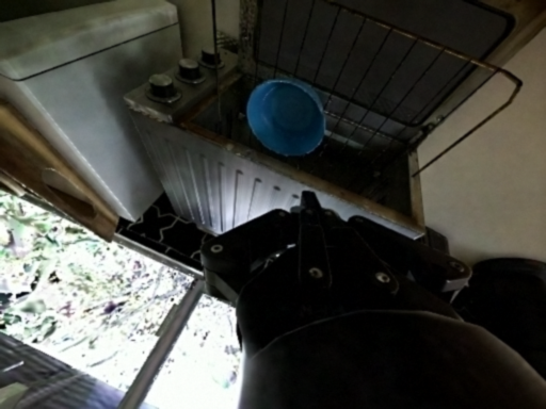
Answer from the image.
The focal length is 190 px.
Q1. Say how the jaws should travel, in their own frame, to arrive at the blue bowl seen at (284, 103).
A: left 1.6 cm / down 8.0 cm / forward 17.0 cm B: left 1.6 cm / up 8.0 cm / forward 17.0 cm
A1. B

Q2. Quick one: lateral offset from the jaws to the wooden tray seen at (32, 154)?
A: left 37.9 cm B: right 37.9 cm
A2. A

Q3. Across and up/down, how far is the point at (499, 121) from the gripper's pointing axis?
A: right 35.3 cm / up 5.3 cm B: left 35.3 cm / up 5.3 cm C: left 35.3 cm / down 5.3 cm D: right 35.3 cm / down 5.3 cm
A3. A

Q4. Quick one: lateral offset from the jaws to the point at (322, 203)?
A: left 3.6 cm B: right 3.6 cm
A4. B

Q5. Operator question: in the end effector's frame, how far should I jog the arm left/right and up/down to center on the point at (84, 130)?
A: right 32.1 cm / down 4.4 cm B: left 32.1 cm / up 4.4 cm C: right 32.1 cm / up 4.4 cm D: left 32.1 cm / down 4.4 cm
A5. B

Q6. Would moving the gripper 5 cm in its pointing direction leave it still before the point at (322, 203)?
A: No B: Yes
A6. B

